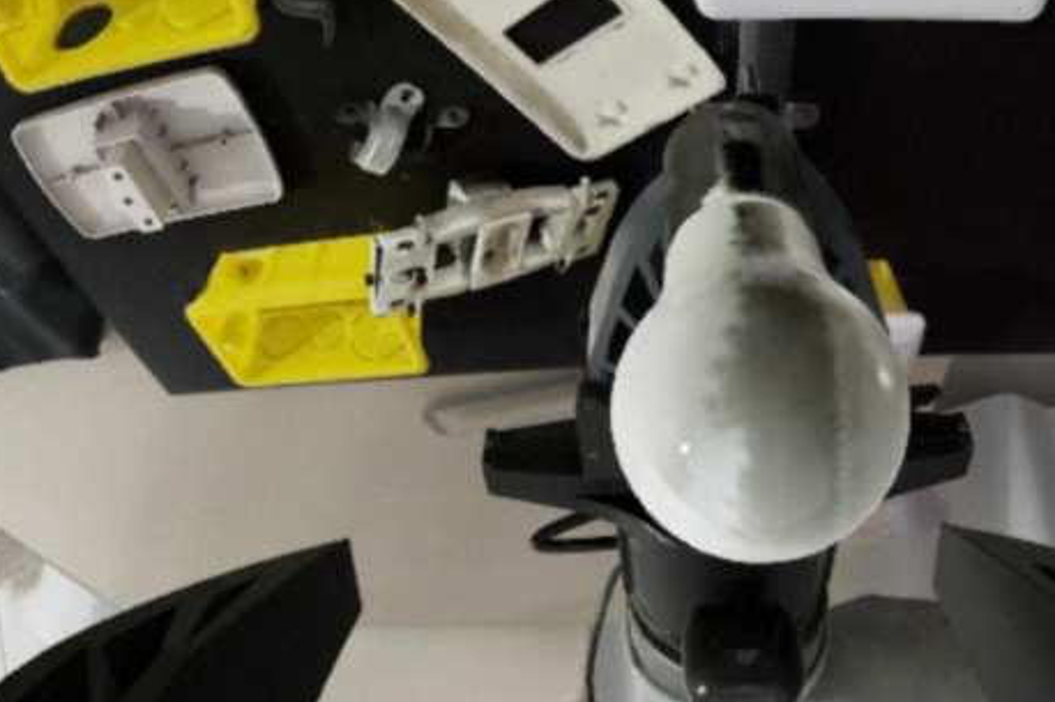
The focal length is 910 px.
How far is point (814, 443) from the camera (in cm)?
15.2
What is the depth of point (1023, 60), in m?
0.326
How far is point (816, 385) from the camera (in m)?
0.152
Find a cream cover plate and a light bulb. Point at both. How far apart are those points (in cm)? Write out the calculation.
Cream cover plate: at (641, 79), depth ≈ 33.9 cm
Light bulb: at (791, 364), depth ≈ 15.2 cm
Gap across the image ≈ 13.8 cm
Depth gap = 33.9 - 15.2 = 18.7 cm
Straight-line distance = √(gap across the image² + depth gap²) = √(13.8² + 18.7²) = 23.2 cm
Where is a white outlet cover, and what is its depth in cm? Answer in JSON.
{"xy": [150, 125], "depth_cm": 33.0}
